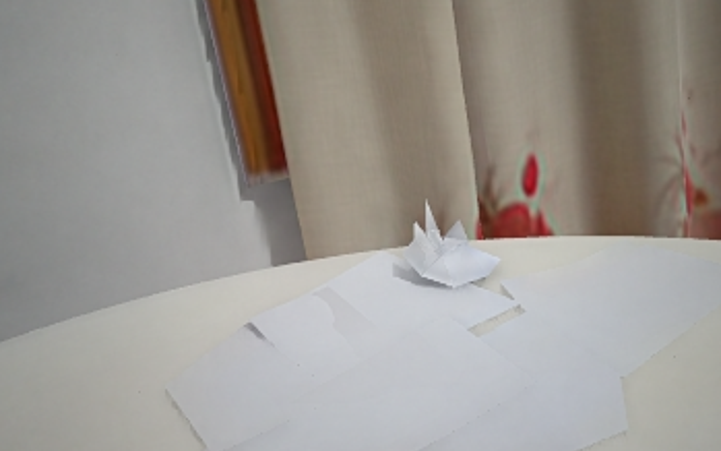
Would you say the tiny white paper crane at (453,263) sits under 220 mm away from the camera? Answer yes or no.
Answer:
no
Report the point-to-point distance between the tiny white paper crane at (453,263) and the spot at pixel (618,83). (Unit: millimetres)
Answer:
411 mm
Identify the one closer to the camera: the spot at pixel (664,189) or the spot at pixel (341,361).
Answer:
the spot at pixel (341,361)
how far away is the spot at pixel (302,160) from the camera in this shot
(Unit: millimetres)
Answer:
848 mm
